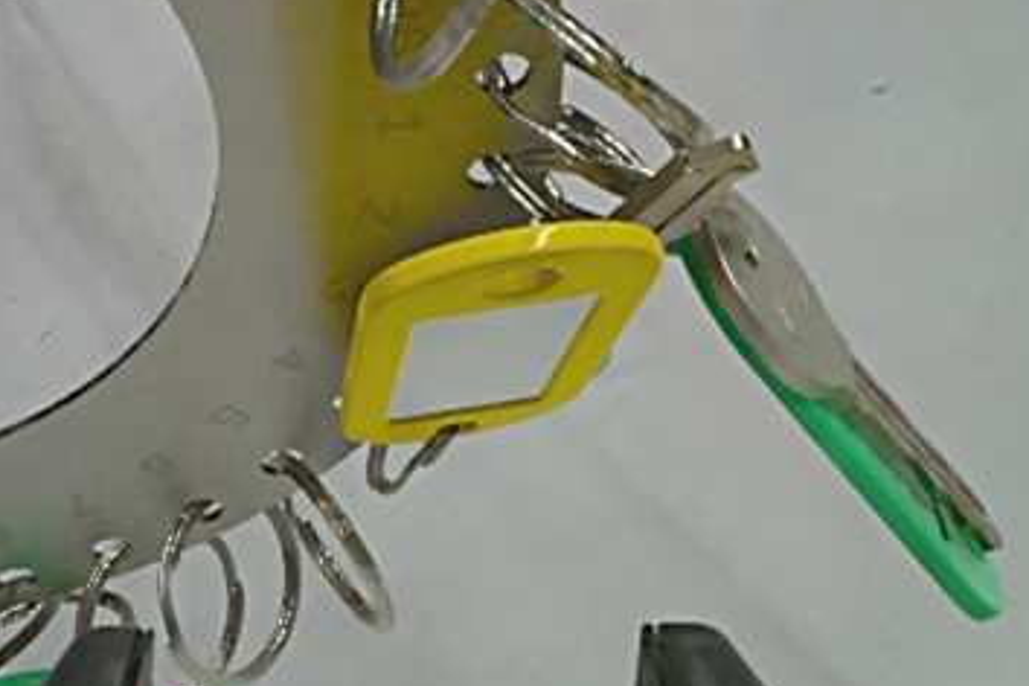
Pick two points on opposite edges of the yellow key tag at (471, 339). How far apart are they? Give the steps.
Real size ≈ 3.3 cm
Opposite edges: (340, 408), (700, 219)
Size in pixels = √((700 − 340)² + (408 − 219)²) = 407 px
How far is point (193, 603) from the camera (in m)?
0.343
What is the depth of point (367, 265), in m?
0.147
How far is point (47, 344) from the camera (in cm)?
43.1
